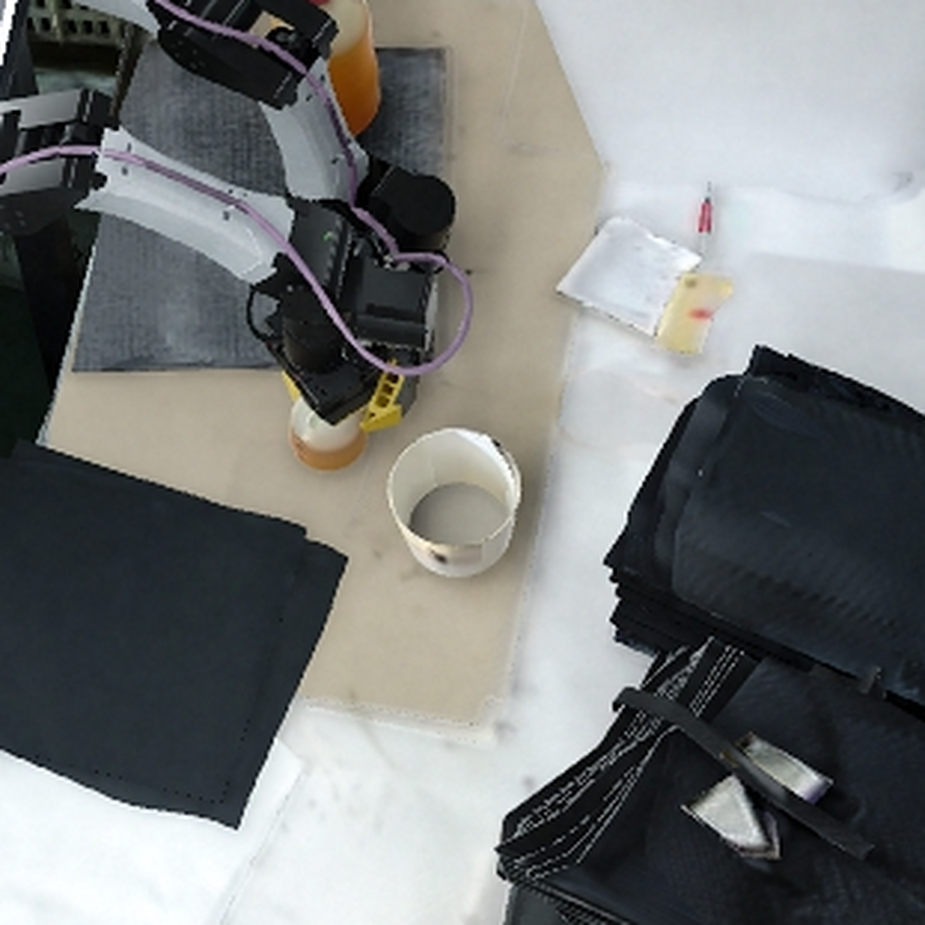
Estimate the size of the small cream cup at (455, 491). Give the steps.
Actual span ≈ 12.7 cm
Edge pixels: (455, 429), (455, 577)
Span in the image = 577 - 429 = 148 px
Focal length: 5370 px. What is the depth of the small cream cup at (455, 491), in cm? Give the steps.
Depth = focal length · actual span / span in the image = 5370 · 12.7 / 148 = 460.8 cm
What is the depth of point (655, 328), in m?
4.730
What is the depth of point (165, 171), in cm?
429.2
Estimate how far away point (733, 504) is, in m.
4.449
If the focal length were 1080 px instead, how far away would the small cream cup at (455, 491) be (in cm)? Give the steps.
Depth = focal length · actual span / span in the image = 1080 · 12.7 / 148 = 92.7 cm
